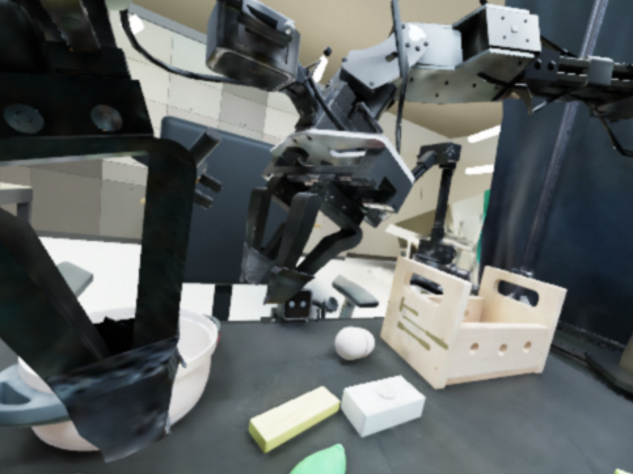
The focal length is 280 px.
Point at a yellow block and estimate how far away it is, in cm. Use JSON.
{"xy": [316, 410], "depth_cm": 23.5}
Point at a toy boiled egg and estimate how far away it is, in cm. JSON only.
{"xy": [346, 343], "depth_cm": 32.7}
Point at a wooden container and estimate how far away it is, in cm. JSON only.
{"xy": [489, 339], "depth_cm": 33.6}
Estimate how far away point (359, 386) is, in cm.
26.0
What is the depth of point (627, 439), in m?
0.290
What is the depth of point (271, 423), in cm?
21.3
